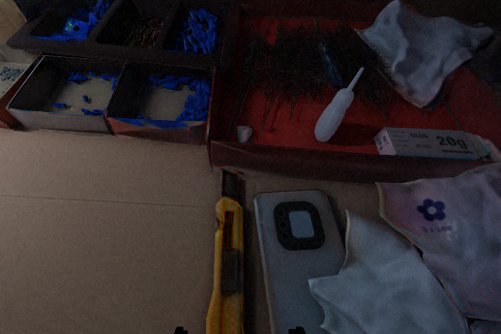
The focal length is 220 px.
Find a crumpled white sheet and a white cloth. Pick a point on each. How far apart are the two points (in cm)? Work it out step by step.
Crumpled white sheet: pixel (373, 283), depth ≈ 17.9 cm
White cloth: pixel (430, 53), depth ≈ 33.8 cm
Gap across the image ≈ 31.8 cm
Depth gap = 33.8 − 17.9 = 15.9 cm
Distance = √(gap across the image² + depth gap²) = √(31.8² + 15.9²) = 35.6 cm
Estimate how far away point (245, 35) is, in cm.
39.4
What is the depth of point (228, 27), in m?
0.342
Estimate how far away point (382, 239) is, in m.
0.209
